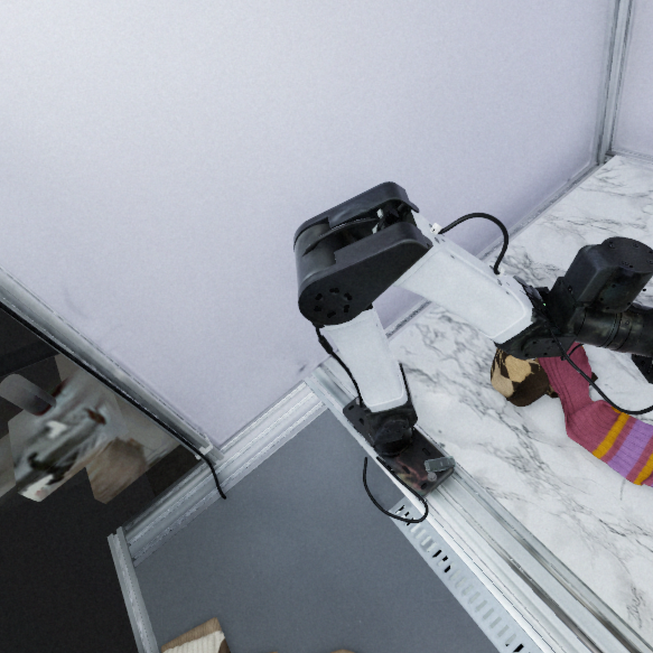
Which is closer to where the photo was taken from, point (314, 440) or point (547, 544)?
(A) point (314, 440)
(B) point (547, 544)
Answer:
(B) point (547, 544)
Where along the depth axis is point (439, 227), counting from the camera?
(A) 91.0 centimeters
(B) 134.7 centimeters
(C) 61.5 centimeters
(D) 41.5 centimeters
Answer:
(D) 41.5 centimeters
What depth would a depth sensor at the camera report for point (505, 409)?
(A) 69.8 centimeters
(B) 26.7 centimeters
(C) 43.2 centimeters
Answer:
(A) 69.8 centimeters
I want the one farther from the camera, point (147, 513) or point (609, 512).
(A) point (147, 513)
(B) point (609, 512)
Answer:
(A) point (147, 513)
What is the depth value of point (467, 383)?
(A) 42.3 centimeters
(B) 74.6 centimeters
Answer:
(B) 74.6 centimeters
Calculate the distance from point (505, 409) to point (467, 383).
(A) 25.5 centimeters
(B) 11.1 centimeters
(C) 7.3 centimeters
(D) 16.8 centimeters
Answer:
(C) 7.3 centimeters
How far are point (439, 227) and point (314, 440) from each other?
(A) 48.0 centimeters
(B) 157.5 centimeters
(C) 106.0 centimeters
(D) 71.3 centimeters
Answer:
(A) 48.0 centimeters
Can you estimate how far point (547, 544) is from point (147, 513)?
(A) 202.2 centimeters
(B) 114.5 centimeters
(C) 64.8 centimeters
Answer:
(C) 64.8 centimeters
